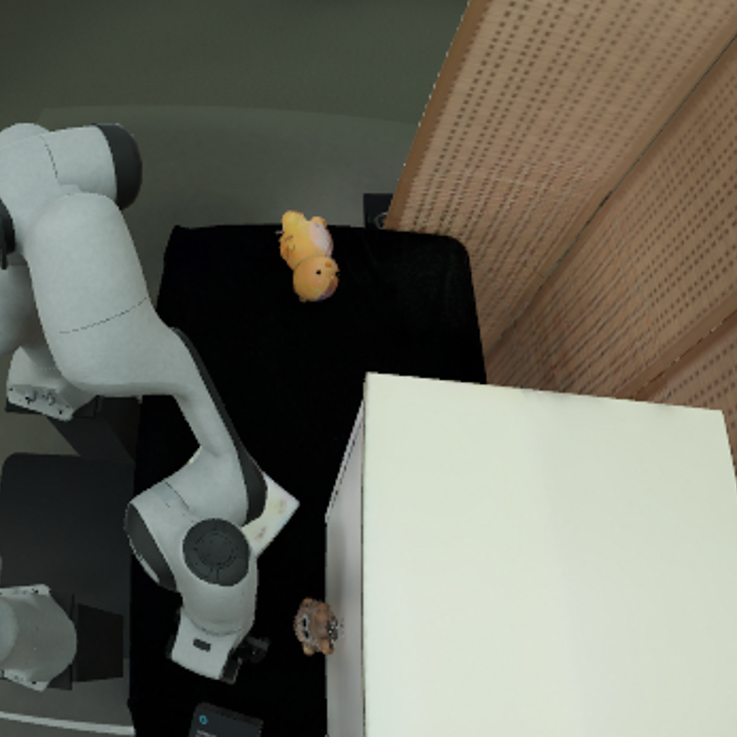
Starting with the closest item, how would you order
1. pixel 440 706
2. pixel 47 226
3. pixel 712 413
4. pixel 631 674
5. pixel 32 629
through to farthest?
pixel 440 706, pixel 631 674, pixel 47 226, pixel 712 413, pixel 32 629

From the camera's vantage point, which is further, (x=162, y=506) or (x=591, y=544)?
(x=162, y=506)

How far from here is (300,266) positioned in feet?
3.853

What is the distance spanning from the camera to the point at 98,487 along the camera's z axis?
151.2 cm

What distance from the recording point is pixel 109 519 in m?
1.476

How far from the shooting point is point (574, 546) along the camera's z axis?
18.13 inches

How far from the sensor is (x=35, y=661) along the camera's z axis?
0.717 m

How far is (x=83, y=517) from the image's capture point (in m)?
1.466

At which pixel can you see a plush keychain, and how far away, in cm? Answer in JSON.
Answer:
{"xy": [313, 627], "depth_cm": 66.7}

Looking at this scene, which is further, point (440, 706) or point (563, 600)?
point (563, 600)

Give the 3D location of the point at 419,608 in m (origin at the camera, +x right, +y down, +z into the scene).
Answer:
(0.036, 0.186, 0.421)

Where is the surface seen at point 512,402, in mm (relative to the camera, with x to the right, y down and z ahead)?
(132, 31, 517)

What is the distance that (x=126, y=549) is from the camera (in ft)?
4.748

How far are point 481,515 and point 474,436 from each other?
0.232 feet

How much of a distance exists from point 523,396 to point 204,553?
344mm

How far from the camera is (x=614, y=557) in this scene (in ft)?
1.510

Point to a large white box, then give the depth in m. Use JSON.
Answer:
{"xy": [557, 542], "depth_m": 0.460}

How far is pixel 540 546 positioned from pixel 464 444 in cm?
11.1

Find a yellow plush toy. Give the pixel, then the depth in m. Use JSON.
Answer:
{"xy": [309, 264], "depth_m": 1.164}

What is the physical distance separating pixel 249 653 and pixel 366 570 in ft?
1.402
